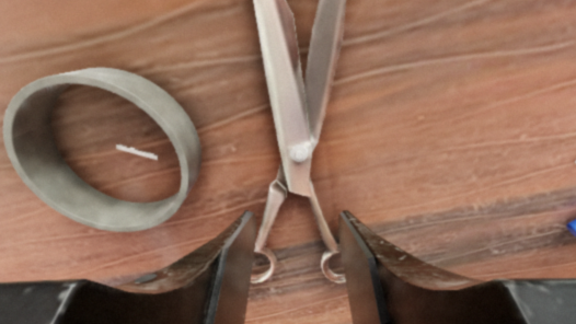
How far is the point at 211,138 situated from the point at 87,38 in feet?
0.197

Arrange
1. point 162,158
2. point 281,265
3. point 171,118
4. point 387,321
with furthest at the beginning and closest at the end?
point 281,265 > point 162,158 > point 171,118 > point 387,321

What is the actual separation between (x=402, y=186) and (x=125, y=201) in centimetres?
14.5

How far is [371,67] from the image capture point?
0.386 ft

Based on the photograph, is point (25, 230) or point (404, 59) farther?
point (25, 230)

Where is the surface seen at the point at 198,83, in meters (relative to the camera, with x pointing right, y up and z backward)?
(-0.038, 0.033, -0.122)

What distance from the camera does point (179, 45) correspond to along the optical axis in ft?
0.380

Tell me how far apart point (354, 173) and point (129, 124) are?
0.109 m

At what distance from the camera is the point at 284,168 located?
132mm

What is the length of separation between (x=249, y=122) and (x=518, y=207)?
0.154 meters

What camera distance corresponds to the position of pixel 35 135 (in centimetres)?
12.3

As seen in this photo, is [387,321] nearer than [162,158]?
Yes

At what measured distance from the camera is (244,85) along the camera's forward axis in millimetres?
122

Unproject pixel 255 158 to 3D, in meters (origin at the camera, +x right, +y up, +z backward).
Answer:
(-0.015, 0.001, -0.136)

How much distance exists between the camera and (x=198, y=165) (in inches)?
5.19

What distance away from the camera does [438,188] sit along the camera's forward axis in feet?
0.468

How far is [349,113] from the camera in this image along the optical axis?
0.126 m
